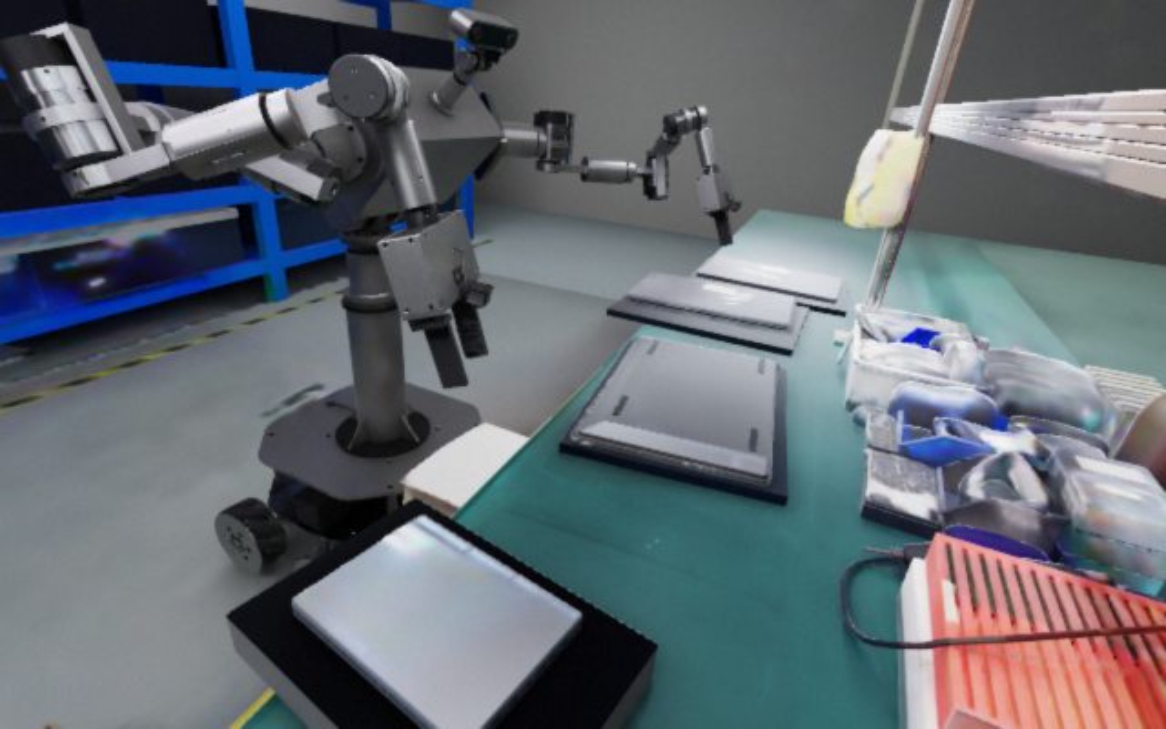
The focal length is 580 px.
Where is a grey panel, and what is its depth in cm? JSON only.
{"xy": [704, 299], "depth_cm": 137.5}
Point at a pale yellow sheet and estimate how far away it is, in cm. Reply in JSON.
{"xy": [886, 161], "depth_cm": 112.1}
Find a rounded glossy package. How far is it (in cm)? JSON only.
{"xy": [970, 410], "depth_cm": 85.0}
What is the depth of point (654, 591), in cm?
60.2
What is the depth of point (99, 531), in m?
1.63
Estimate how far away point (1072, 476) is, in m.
0.68
